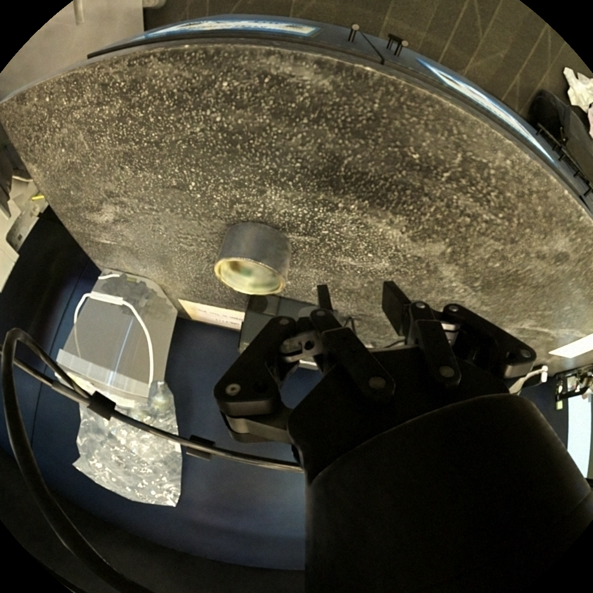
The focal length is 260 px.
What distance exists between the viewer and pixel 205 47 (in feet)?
0.351

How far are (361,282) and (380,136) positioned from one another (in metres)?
0.219

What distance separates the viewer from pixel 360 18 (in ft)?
1.521

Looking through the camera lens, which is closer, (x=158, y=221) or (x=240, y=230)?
(x=240, y=230)

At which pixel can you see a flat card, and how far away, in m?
(218, 314), 0.564 m

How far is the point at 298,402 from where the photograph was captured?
613mm

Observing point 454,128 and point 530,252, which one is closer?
point 454,128

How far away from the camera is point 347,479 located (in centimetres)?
4.0

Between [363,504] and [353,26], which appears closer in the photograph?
[363,504]

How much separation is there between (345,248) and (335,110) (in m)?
0.166

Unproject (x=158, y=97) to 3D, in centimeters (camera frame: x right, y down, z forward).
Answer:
(-11.1, -16.1, 14.1)

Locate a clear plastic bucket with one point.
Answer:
[132, 358]

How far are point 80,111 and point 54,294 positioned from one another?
0.784 m

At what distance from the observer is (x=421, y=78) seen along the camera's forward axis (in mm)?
215

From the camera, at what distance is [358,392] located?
77 millimetres

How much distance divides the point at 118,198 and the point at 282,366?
0.986ft

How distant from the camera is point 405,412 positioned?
0.069 meters

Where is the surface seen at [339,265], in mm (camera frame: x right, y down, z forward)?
(55, -40, 325)

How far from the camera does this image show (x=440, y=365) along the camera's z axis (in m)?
0.077
